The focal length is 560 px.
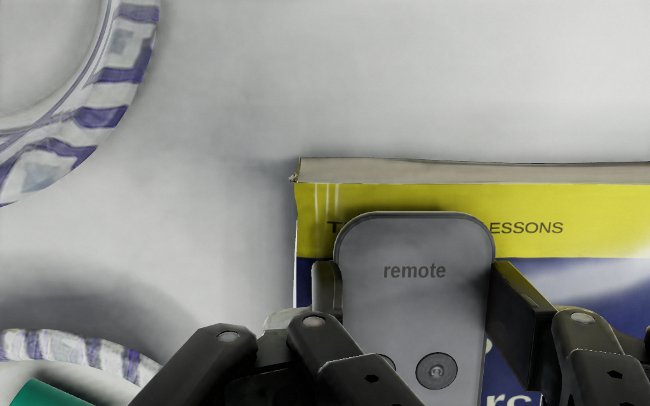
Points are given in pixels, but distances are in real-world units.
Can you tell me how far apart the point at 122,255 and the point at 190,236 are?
2.8 cm

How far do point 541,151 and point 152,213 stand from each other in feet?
0.498

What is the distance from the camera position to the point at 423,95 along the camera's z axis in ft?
0.682

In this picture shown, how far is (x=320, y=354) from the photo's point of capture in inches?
4.29

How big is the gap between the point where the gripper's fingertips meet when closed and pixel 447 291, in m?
0.013

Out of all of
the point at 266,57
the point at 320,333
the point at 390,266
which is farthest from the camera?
the point at 266,57

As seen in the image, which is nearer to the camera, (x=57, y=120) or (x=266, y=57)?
(x=57, y=120)

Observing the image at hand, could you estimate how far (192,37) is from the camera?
0.652ft

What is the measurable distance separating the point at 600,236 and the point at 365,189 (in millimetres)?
77

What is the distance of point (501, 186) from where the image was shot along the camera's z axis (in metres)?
0.172

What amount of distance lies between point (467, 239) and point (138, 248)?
12.8 centimetres

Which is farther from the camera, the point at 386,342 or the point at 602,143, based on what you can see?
the point at 602,143

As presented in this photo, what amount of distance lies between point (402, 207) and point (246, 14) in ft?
0.293

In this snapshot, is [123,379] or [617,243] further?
[123,379]

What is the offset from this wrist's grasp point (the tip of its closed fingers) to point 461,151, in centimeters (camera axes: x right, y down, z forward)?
(2.7, -4.4, 4.3)

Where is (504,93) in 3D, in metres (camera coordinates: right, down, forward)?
(0.067, -0.041, 0.209)

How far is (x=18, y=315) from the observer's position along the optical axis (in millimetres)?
223

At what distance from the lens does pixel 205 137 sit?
0.208 meters

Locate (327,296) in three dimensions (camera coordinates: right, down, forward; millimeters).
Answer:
(1, 23, 140)

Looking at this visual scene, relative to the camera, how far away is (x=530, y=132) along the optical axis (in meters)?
0.213

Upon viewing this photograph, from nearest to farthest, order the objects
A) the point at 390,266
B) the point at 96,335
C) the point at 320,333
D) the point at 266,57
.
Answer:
1. the point at 320,333
2. the point at 390,266
3. the point at 266,57
4. the point at 96,335

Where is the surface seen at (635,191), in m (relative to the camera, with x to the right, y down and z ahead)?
(0.097, -0.003, 0.174)

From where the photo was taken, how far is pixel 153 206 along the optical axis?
0.702ft

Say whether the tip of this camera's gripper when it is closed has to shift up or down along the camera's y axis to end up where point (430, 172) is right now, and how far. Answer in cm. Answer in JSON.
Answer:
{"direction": "up", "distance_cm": 3.5}

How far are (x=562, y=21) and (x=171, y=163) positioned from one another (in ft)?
0.503

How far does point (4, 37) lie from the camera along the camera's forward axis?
194 millimetres

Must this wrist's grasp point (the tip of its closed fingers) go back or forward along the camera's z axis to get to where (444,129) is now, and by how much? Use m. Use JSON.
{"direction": "forward", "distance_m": 0.040}
